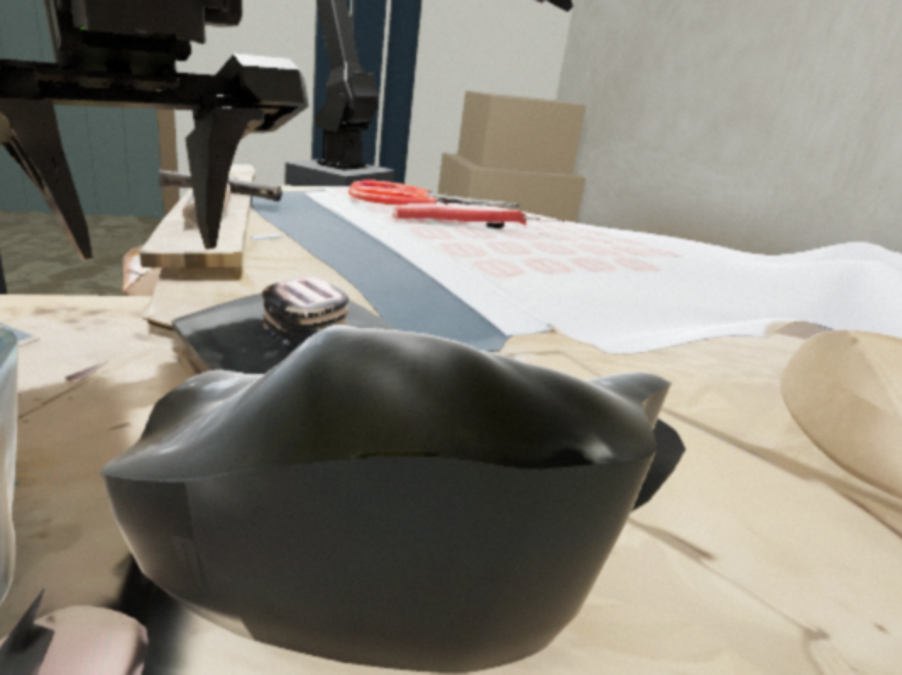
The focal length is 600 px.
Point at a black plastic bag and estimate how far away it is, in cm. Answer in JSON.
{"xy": [445, 457], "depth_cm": 13.9}
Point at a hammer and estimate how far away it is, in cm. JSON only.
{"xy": [276, 193], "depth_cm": 67.8}
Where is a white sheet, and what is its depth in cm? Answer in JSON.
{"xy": [517, 320], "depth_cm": 43.1}
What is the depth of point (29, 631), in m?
0.182
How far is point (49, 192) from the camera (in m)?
0.285
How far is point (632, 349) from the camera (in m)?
0.372
